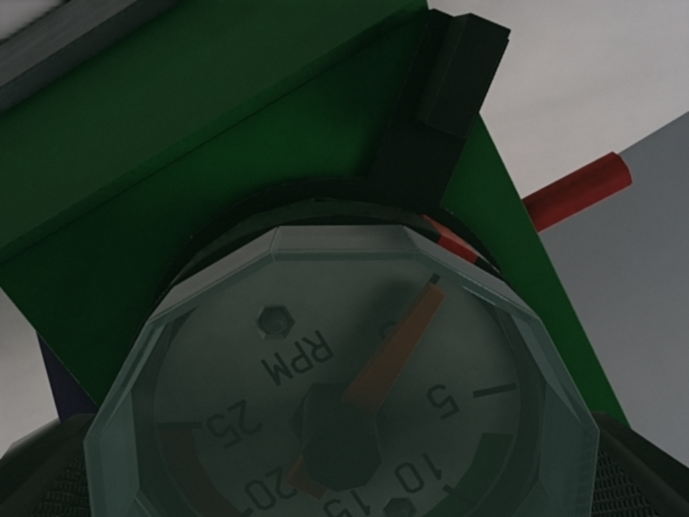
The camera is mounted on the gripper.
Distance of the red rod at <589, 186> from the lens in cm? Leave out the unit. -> 17
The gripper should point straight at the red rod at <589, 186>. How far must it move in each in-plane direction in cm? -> 7 to the right / 4 up
